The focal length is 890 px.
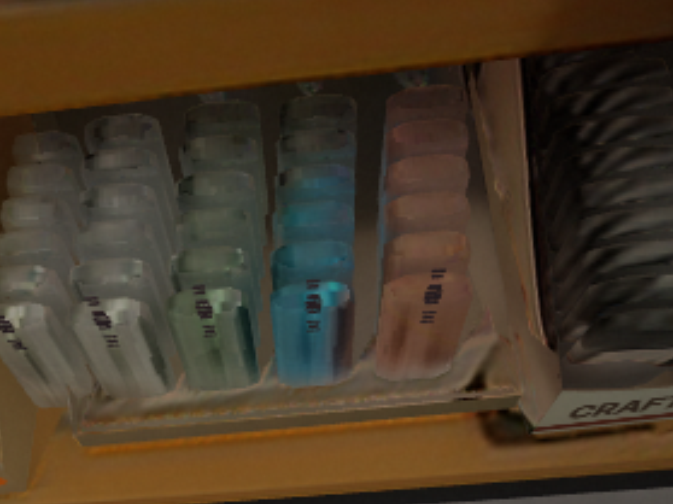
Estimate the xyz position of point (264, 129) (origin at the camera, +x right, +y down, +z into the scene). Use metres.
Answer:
(-0.029, -0.046, 0.348)

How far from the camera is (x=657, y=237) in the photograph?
0.794 feet

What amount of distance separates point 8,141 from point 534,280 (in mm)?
170

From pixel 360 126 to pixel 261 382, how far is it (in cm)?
11.0

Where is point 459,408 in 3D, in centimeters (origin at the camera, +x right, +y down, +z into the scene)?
(4.1, 5.4, 31.0)

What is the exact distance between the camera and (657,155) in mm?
242

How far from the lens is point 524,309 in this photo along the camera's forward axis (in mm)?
295

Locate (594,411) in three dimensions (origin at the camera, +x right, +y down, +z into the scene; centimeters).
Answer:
(8.1, 5.2, 29.8)

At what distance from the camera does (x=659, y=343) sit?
23.9cm

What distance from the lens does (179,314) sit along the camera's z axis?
0.846 feet

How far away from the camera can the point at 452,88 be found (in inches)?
11.79

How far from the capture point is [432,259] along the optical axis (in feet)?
0.89

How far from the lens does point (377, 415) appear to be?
308 millimetres

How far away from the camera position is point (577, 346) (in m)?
0.25
